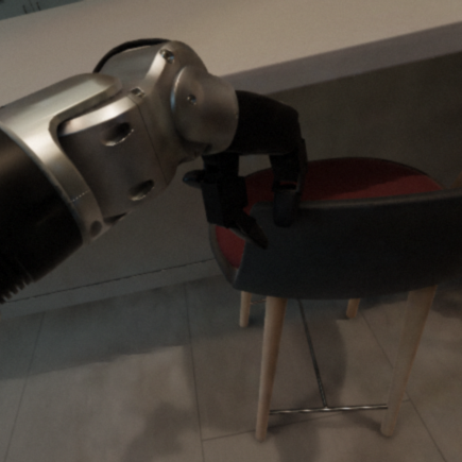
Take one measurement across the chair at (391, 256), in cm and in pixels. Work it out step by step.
True size: about 54.8 cm
Opposite edges: (388, 160), (398, 410)
Size in pixels = sqrt((398 - 388)^2 + (410 - 160)^2) = 250 px
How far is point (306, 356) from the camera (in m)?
1.005
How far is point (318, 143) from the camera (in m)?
0.915
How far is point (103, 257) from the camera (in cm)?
113.1
